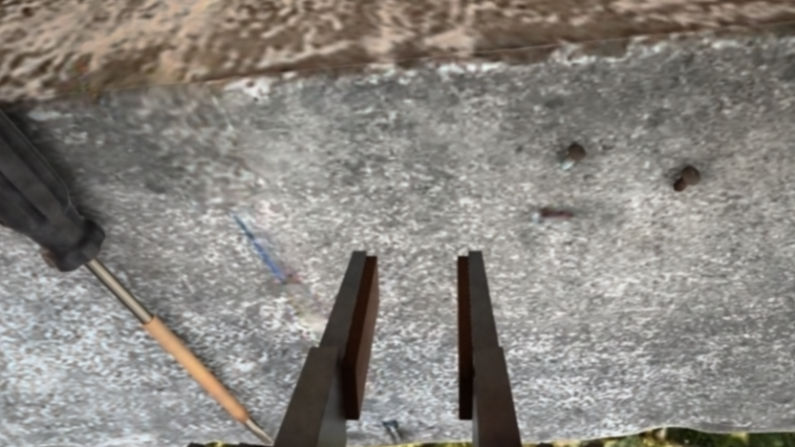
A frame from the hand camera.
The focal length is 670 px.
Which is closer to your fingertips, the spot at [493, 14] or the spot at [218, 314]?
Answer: The spot at [493, 14].
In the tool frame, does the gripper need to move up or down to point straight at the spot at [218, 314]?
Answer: Down.
